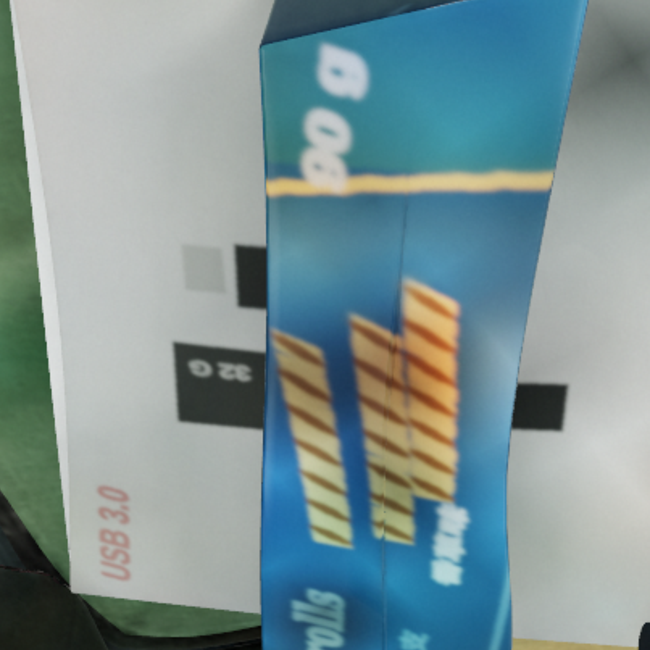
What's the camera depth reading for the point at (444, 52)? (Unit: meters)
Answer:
0.196
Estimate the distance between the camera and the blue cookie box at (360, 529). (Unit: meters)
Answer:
0.258
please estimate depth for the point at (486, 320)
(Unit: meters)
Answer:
0.227
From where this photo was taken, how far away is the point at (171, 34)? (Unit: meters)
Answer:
0.246
